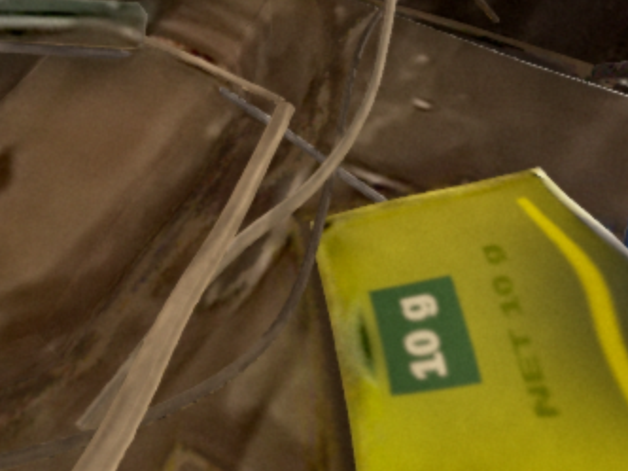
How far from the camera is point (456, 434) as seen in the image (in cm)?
9.2

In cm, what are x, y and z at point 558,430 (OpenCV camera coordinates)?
(3.6, 2.8, 9.0)

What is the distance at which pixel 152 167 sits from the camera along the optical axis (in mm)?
114

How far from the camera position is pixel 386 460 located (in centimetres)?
9.2

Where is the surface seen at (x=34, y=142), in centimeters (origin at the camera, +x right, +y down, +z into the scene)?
(-5.7, -1.9, 11.1)

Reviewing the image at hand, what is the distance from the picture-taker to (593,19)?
0.604 feet

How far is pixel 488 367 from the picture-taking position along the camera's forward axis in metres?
0.095

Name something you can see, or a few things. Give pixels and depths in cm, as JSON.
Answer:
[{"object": "yellow-green sachet", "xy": [483, 303], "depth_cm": 9.9}, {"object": "thin pale wire", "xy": [2, 46], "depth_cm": 10.7}]

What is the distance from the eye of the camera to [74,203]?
0.361 ft

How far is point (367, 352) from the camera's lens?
98 mm

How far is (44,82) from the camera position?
0.113m
